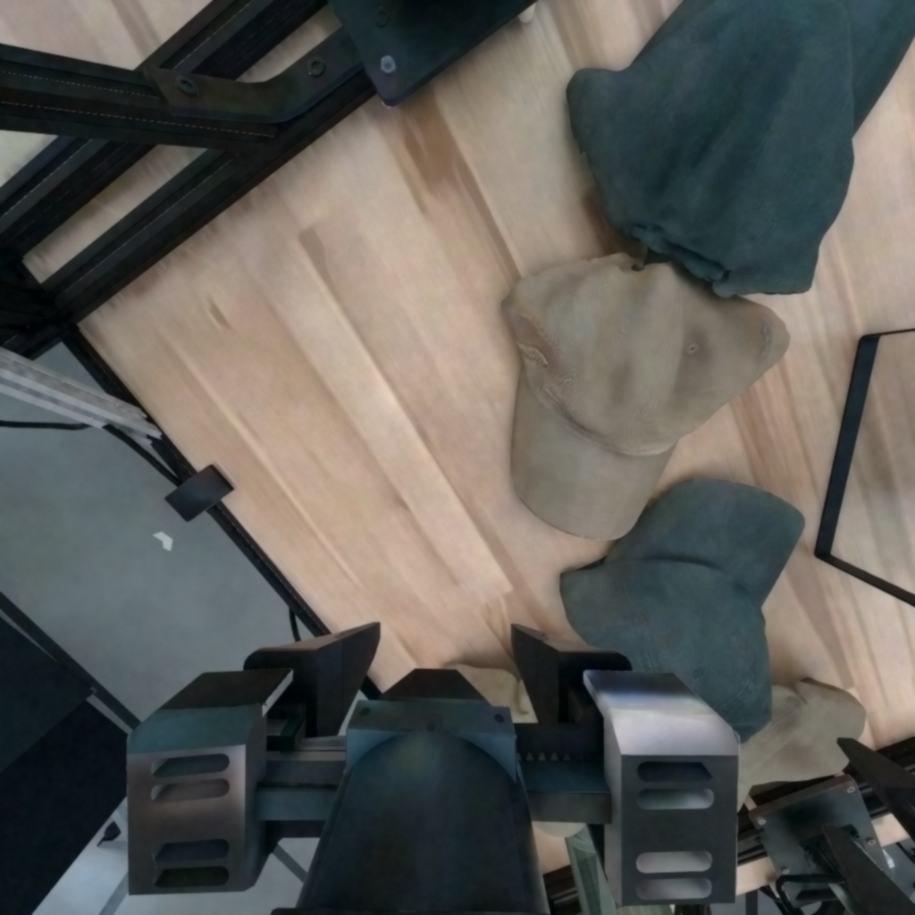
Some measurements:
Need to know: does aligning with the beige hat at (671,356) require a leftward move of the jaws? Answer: no
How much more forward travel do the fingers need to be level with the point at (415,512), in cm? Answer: 10.6
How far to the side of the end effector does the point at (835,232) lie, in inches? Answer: right 12.0
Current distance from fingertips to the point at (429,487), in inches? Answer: 5.1
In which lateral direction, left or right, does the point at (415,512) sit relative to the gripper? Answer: left
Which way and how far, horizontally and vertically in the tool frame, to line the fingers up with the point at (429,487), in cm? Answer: left 1.9; up 8.0
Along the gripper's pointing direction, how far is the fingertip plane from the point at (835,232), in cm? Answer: 4.6
